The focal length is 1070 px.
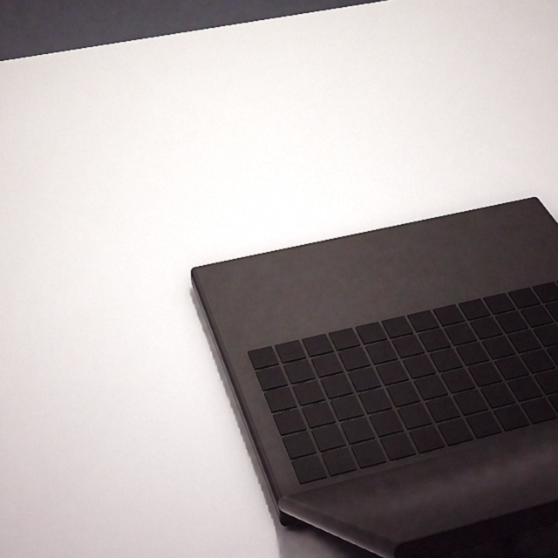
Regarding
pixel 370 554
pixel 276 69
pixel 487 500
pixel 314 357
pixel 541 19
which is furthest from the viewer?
pixel 541 19

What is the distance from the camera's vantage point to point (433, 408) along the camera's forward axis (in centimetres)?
53.0

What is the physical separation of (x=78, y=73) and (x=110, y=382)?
0.307 m

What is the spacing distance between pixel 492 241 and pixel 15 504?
0.304 meters

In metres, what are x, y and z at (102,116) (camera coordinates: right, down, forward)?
(-0.123, -0.113, 0.743)

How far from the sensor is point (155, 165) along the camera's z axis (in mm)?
702

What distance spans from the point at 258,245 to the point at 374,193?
0.292 ft

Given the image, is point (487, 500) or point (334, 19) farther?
point (334, 19)

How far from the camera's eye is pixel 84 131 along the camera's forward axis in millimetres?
730

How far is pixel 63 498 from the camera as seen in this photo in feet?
1.670

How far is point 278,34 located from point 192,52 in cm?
7.0

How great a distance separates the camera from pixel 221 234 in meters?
0.650

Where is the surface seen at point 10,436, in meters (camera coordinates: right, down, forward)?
(-0.134, 0.079, 0.537)

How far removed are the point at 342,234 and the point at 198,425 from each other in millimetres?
168

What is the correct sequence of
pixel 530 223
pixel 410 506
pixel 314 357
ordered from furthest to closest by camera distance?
pixel 530 223, pixel 314 357, pixel 410 506

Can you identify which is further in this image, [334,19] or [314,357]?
[334,19]

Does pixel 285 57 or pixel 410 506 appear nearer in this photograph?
pixel 410 506

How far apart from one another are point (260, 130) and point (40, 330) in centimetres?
22.5

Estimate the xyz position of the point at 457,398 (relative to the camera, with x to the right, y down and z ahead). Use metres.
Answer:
(0.089, 0.060, 0.535)

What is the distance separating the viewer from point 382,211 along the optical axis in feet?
2.188

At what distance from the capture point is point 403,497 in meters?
0.406

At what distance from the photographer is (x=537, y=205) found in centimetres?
64.9

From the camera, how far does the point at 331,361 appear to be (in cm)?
55.3
